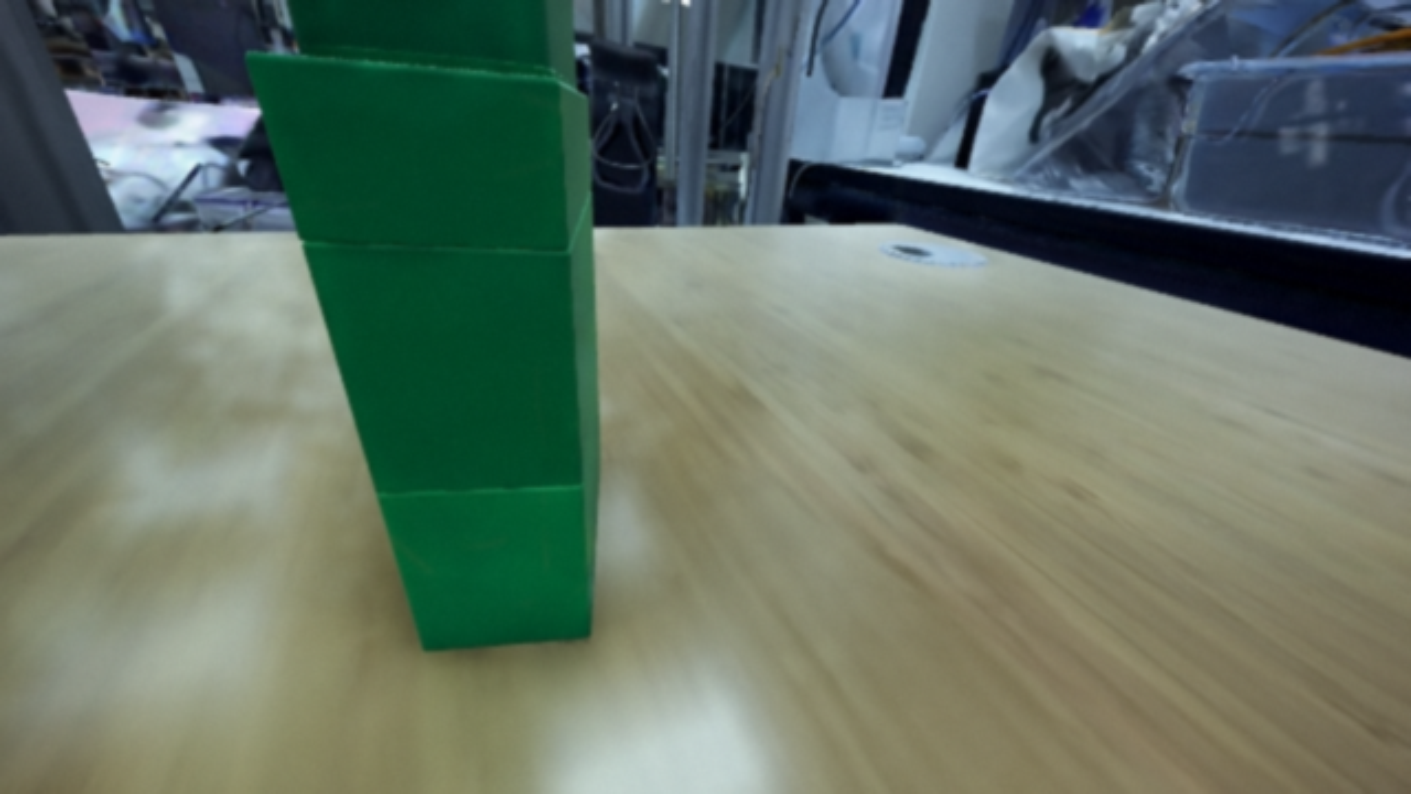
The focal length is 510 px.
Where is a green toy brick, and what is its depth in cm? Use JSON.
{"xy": [422, 159], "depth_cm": 5.8}
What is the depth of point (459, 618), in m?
0.093
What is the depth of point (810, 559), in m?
0.124
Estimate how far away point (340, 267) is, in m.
0.062
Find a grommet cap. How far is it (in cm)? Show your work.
Pixel: (964, 259)
Opposite edges: (882, 246), (987, 259)
Size in the image = sqrt((987 - 882)^2 + (259 - 246)^2) = 106 px
Real size: about 9.0 cm
Distance = focal length * real size / size in the image = 510 * 9.0 / 106 = 43.3 cm
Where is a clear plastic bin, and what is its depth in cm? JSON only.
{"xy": [1301, 117], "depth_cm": 44.5}
